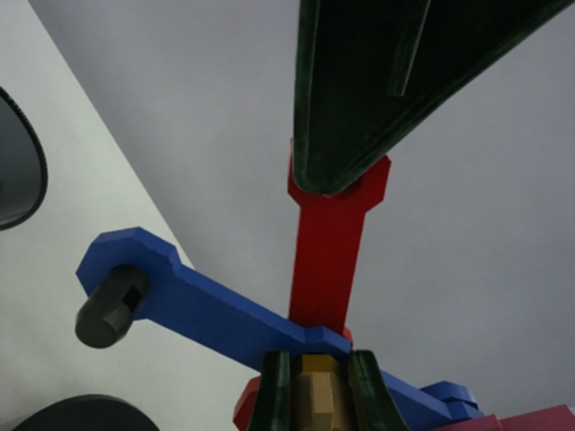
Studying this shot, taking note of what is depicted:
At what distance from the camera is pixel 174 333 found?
403mm

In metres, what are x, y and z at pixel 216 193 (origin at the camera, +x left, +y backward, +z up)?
(0.097, -0.497, 0.030)

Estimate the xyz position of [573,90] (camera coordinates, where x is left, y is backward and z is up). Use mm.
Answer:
(-354, -451, 155)

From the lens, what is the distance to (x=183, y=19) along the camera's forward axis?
1.375 feet

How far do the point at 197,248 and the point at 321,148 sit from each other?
1.500ft

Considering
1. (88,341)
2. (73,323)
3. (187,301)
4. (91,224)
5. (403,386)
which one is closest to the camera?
(88,341)

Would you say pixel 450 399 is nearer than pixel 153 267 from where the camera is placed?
No

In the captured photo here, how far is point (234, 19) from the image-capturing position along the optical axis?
1.376ft

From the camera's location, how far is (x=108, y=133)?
1.428 ft

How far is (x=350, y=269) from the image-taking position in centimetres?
11.9

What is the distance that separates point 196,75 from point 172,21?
6.2 centimetres

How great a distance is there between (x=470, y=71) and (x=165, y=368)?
375mm

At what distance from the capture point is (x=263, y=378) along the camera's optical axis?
104mm

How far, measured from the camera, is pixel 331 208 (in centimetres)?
11.0

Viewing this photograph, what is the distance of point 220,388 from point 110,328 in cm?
40.8

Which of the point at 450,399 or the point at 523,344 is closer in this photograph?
the point at 450,399

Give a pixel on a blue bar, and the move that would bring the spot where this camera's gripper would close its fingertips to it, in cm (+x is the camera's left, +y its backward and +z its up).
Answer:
(184, 298), offset (4.0, 1.0, 3.1)

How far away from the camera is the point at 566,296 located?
563 millimetres
